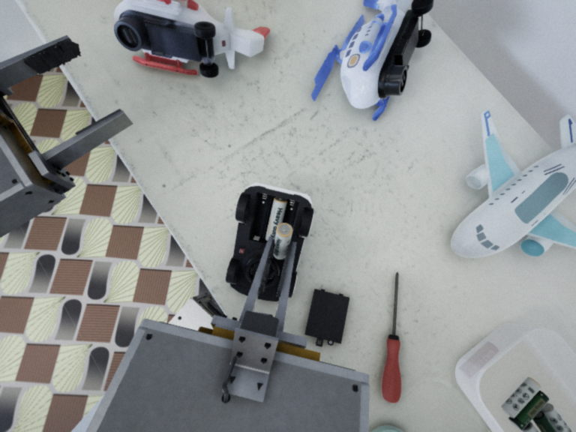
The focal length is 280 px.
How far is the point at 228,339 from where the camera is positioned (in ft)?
0.64

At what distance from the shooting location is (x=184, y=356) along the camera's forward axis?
7.26 inches

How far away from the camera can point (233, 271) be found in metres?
0.30

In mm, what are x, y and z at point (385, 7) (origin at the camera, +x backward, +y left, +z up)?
(-374, -132, 283)

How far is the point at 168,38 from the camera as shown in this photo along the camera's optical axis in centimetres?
33.6

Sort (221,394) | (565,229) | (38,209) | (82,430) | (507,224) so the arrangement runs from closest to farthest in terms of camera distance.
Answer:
(221,394)
(38,209)
(507,224)
(565,229)
(82,430)

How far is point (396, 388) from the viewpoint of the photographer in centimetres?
30.5

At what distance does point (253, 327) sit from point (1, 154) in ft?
0.88

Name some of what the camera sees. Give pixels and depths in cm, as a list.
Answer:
- red handled screwdriver [392, 367]: 31.3 cm
- black battery cover [326, 304]: 33.4 cm
- white battery [280, 254]: 26.5 cm

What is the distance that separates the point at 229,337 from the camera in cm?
19.8

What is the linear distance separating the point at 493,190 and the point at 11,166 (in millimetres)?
494

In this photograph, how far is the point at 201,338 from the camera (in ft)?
0.63

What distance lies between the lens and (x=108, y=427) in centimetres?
16.0

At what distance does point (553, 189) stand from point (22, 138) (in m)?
0.55

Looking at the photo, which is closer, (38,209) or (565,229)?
(38,209)

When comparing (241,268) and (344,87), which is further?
(344,87)

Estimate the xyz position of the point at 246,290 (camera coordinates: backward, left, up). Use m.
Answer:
(-0.321, 0.049, -0.087)

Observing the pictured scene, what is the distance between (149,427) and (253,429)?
0.06 meters
